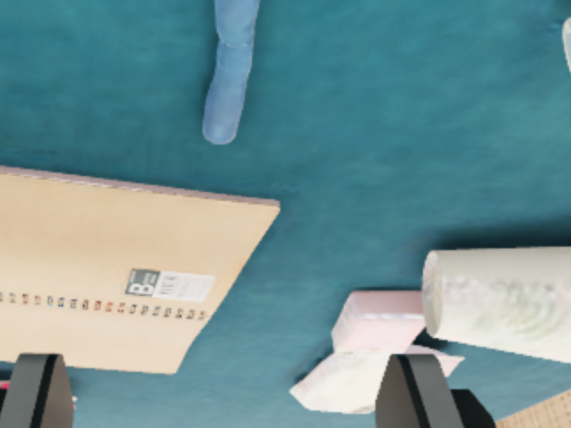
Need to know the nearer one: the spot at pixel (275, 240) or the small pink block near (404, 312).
The spot at pixel (275, 240)
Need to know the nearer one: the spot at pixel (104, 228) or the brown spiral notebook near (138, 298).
The spot at pixel (104, 228)
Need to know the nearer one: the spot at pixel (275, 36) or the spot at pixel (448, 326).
The spot at pixel (275, 36)
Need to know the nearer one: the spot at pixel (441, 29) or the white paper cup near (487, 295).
The spot at pixel (441, 29)
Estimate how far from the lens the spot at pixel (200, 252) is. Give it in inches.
14.9 inches
